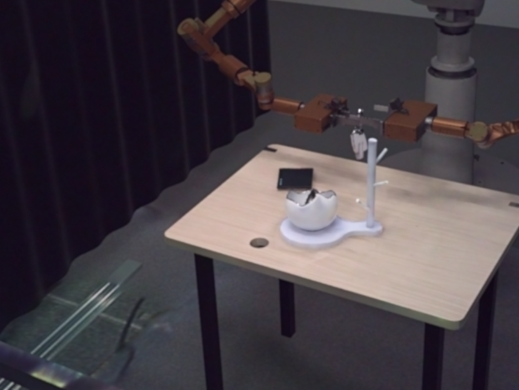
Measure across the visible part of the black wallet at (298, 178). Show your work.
True size ≈ 9.8 cm
Edge pixels: (277, 178), (312, 178)
Size in the image = 312 − 277 = 35 px
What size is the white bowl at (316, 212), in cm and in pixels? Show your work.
True size ≈ 13.1 cm
Edge pixels: (285, 210), (337, 210)
Size in the image = 337 − 285 = 52 px
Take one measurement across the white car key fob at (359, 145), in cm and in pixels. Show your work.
True size ≈ 8.6 cm
Edge pixels: (355, 127), (363, 157)
Size in the image = √((363 − 355)² + (157 − 127)²) = 31 px
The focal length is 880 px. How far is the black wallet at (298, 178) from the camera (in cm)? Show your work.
Distance from the camera = focal length × true size / size in the image = 880 × 9.8 / 35 = 246.4 cm
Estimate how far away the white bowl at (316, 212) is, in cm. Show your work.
Distance from the camera = focal length × true size / size in the image = 880 × 13.1 / 52 = 221.7 cm
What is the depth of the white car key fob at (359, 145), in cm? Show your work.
Distance from the camera = focal length × true size / size in the image = 880 × 8.6 / 31 = 244.1 cm
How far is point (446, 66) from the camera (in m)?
2.829
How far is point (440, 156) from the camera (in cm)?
293.9
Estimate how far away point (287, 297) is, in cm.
284.5
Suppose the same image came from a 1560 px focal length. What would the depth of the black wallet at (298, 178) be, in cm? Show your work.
Distance from the camera = focal length × true size / size in the image = 1560 × 9.8 / 35 = 436.8 cm
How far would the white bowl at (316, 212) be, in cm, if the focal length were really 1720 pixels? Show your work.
Distance from the camera = focal length × true size / size in the image = 1720 × 13.1 / 52 = 433.3 cm
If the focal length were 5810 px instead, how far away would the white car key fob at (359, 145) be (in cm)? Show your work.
Distance from the camera = focal length × true size / size in the image = 5810 × 8.6 / 31 = 1611.8 cm
